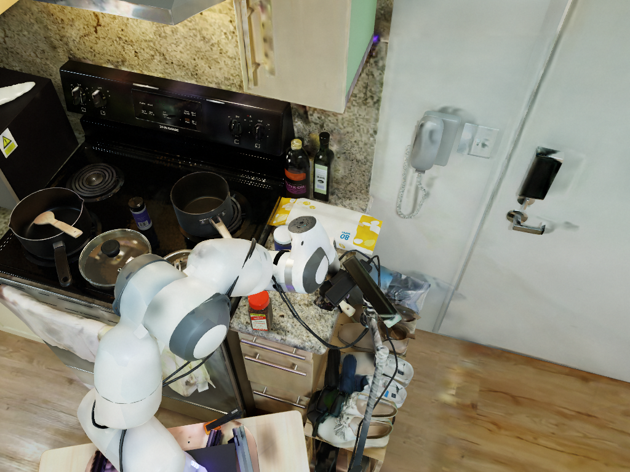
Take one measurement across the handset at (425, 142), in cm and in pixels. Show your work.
Physical size ~ 7.3 cm
Opposite edges: (414, 139), (439, 146)
Size in the image = sqrt((439 - 414)**2 + (146 - 139)**2) = 26 px
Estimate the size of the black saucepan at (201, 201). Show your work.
Physical size ~ 20.4 cm
Opposite edges: (201, 171), (201, 236)
Size in the image = 236 - 171 = 65 px
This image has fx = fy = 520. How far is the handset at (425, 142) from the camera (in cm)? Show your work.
Distance from the camera = focal length * physical size / size in the image = 520 * 7.3 / 26 = 146.0 cm
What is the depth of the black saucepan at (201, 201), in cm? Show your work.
Distance from the camera = focal length * physical size / size in the image = 520 * 20.4 / 65 = 163.2 cm
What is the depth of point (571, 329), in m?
2.066
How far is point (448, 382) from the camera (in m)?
2.257
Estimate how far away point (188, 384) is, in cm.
159.7
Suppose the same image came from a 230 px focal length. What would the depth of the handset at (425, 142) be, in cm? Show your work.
Distance from the camera = focal length * physical size / size in the image = 230 * 7.3 / 26 = 64.6 cm
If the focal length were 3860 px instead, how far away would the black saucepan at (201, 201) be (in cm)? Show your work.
Distance from the camera = focal length * physical size / size in the image = 3860 * 20.4 / 65 = 1211.4 cm
